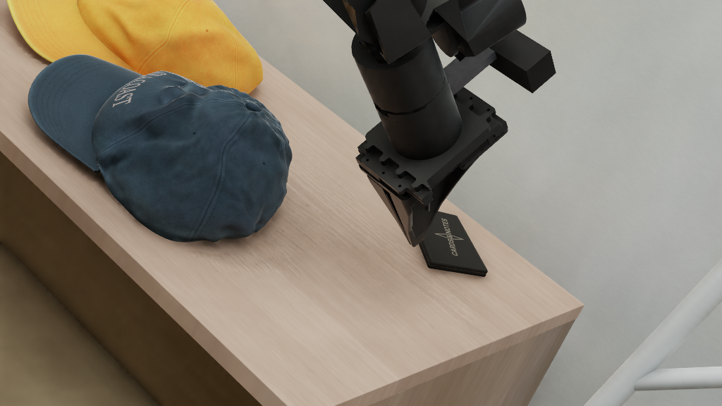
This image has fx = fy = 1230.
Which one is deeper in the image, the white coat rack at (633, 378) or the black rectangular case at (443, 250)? The black rectangular case.
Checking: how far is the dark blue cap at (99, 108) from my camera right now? 1.065m.
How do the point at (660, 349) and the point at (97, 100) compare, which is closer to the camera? The point at (660, 349).
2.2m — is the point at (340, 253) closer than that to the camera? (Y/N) Y.
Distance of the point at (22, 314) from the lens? 1.137m.
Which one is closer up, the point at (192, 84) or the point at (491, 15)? The point at (491, 15).
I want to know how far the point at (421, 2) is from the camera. 0.814m.
